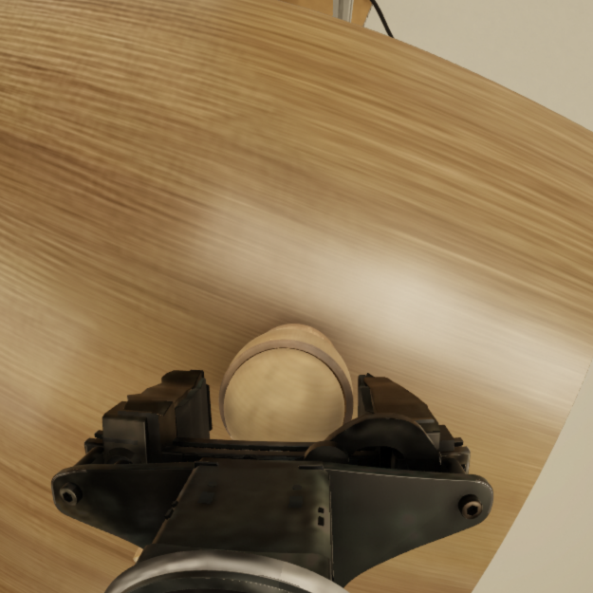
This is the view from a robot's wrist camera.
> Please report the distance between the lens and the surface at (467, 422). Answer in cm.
22 centimetres
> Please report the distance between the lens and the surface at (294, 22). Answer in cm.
21 centimetres
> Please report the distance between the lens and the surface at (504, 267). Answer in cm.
21 centimetres
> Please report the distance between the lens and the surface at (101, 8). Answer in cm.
21 centimetres
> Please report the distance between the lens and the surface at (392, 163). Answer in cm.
21 centimetres
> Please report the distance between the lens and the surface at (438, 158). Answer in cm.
21 centimetres
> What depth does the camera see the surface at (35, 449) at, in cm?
24 centimetres
